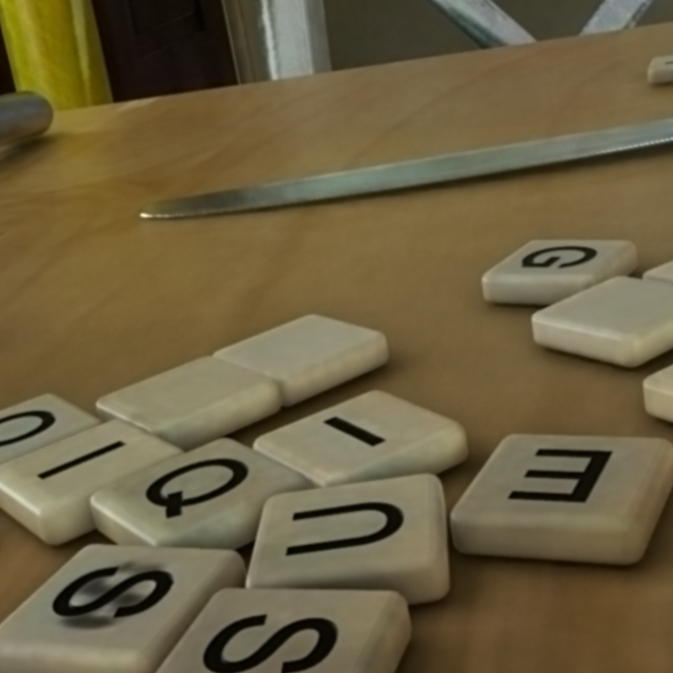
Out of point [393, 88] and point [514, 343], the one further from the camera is point [393, 88].
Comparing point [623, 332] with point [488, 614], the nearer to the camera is point [488, 614].
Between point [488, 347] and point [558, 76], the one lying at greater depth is point [558, 76].
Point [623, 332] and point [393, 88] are 28.4 centimeters apart.
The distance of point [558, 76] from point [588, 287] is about 22.5 centimeters.
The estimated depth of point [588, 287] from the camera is 18.2 centimeters.
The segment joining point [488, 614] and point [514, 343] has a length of 6.9 centimeters.
